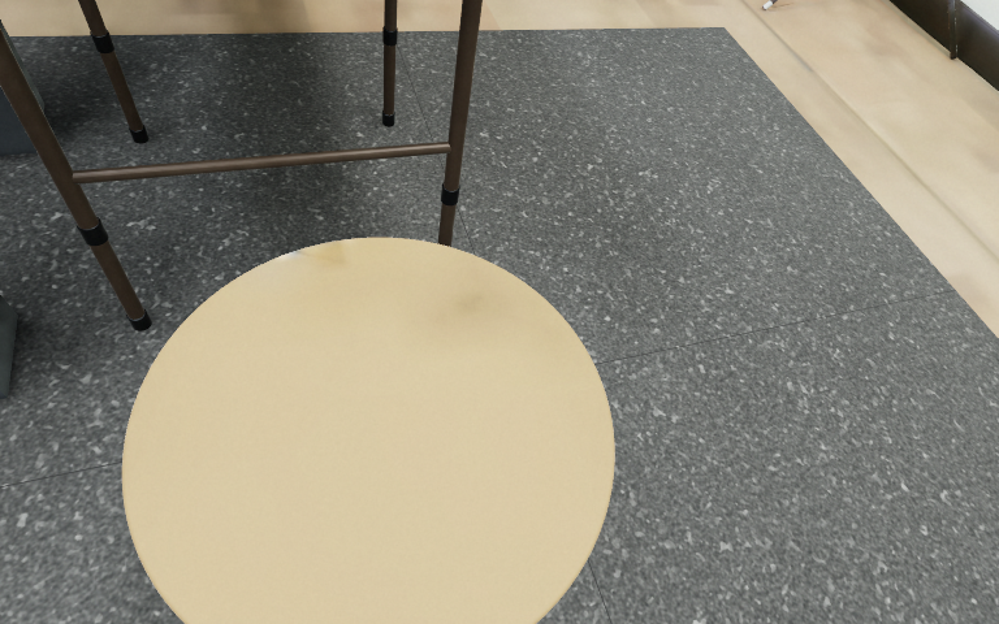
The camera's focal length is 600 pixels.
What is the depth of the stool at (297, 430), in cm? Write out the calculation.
Actual span ≈ 32.7 cm
Endpoints: (126, 430), (613, 430)
Span in pixels = 613 − 126 = 487 px
Depth = focal length × actual span / span in pixels = 600 × 32.7 / 487 = 40.3 cm
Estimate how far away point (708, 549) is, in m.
0.85
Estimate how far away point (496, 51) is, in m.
1.50
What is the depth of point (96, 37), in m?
0.95
